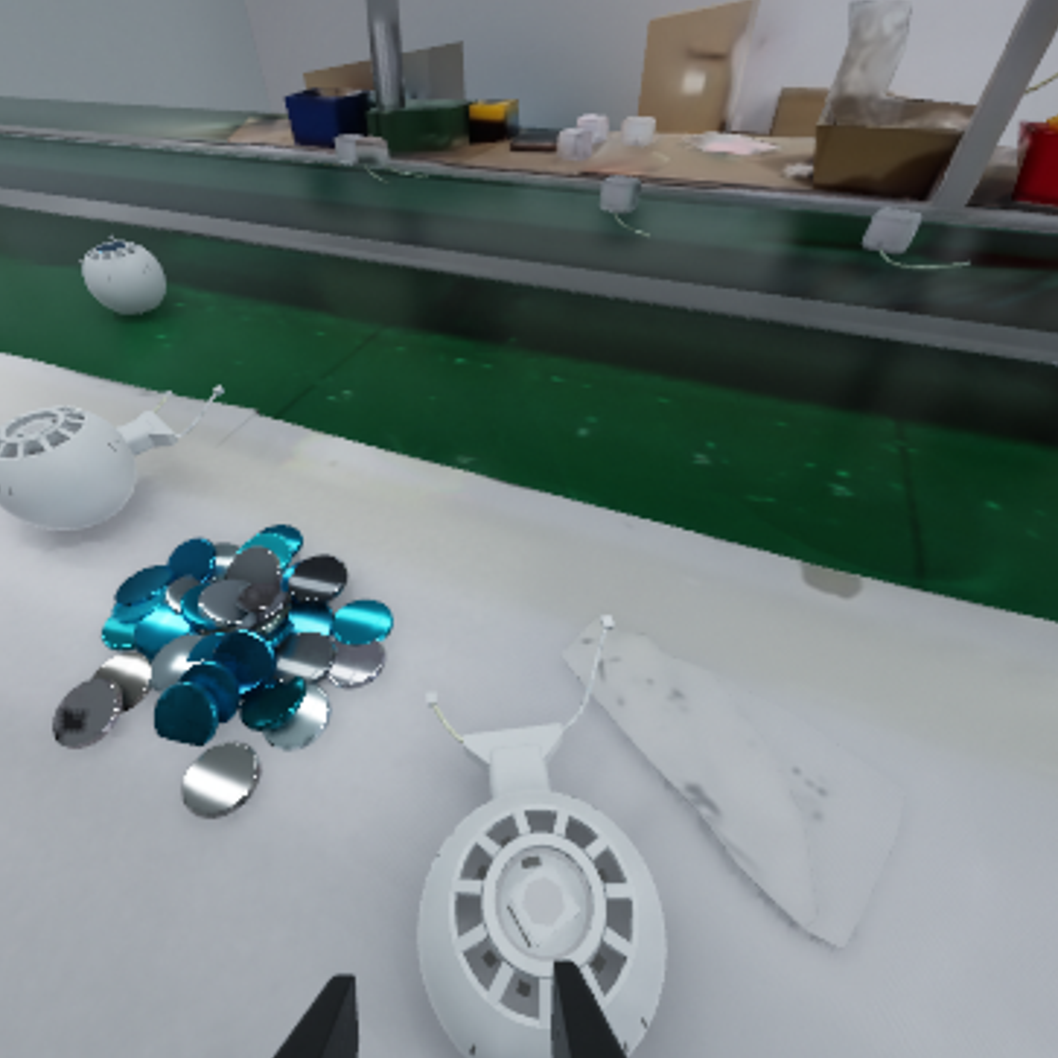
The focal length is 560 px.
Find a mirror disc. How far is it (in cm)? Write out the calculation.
Pixel: (351, 616)
Edges: (332, 623), (392, 623)
Span in the image = 392 - 332 = 60 px
True span ≈ 2.7 cm
Depth = focal length × true span / span in the image = 560 × 2.7 / 60 = 25.2 cm
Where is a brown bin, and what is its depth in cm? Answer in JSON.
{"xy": [861, 120], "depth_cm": 72.7}
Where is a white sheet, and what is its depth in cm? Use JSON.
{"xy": [744, 788], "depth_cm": 20.2}
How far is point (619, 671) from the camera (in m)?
0.24
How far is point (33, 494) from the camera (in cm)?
26.9
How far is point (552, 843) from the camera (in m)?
0.14
